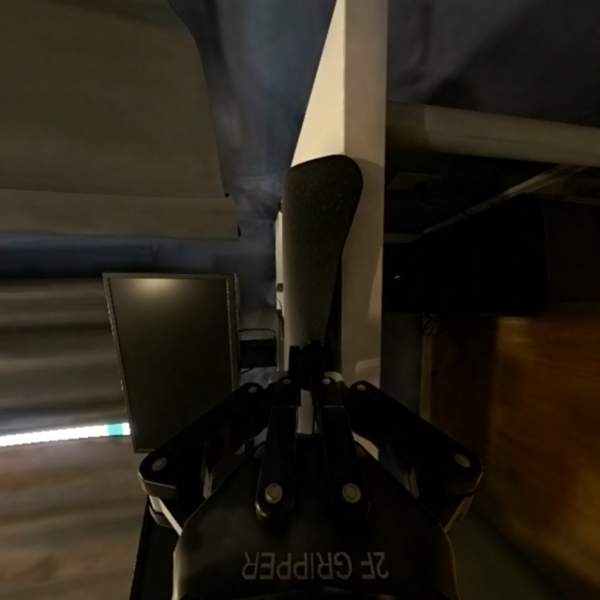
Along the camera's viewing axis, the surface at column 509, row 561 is 0.708 metres out.
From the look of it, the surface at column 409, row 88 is 0.370 metres from the camera.
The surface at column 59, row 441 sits 0.789 metres from the camera.
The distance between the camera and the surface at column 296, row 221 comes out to 0.192 metres.
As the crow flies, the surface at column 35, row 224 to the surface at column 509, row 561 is 1.674 metres.
